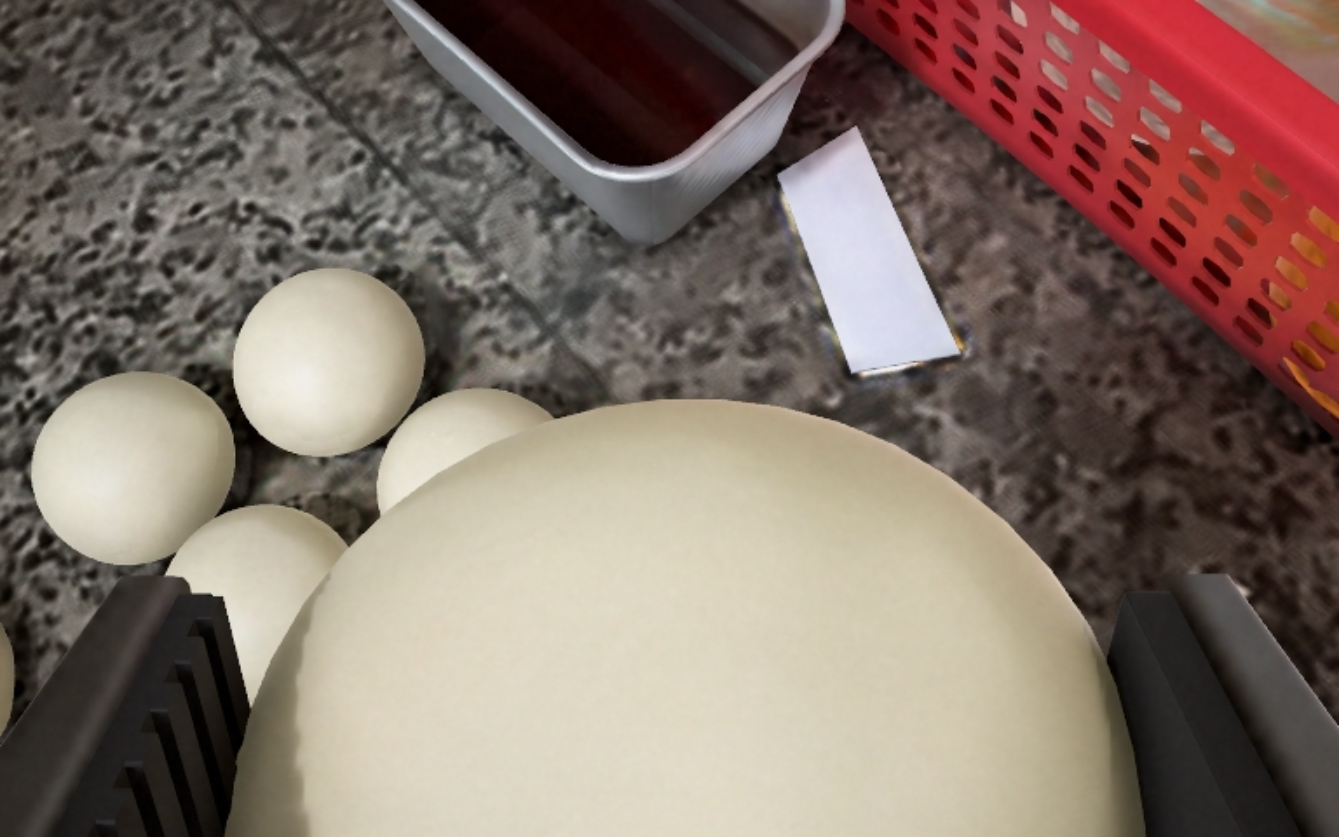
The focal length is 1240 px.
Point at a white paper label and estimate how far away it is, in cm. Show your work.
Location: (842, 234)
Opposite edges: (818, 281), (908, 239)
Apparent size = sqrt((908 - 818)^2 + (281 - 239)^2) = 99 px
Real size: about 3.0 cm
Depth = focal length * real size / apparent size = 1240 * 3.0 / 99 = 37.6 cm
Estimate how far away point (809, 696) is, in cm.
7.2
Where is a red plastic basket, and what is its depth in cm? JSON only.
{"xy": [1186, 232], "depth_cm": 31.9}
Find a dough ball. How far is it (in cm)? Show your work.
Location: (157, 469)
Opposite edges: (61, 538), (205, 394)
Apparent size = sqrt((205 - 61)^2 + (538 - 394)^2) = 204 px
Real size: about 5.2 cm
Depth = focal length * real size / apparent size = 1240 * 5.2 / 204 = 31.6 cm
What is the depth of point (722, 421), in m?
0.090
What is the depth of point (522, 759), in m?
0.072
